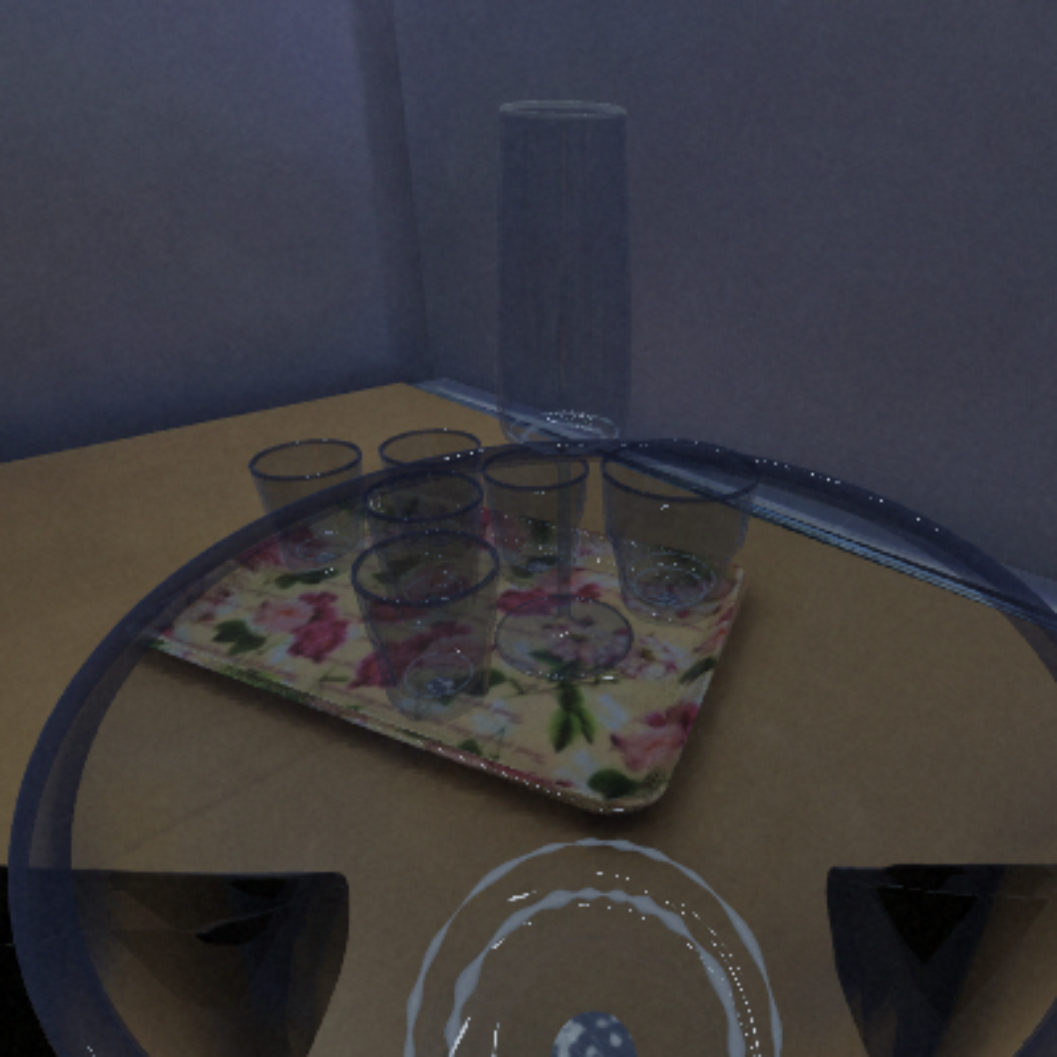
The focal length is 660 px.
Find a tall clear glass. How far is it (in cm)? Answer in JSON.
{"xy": [574, 260], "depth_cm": 24.8}
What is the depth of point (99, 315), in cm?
64.2
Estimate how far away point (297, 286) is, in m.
0.759
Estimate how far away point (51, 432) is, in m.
0.647
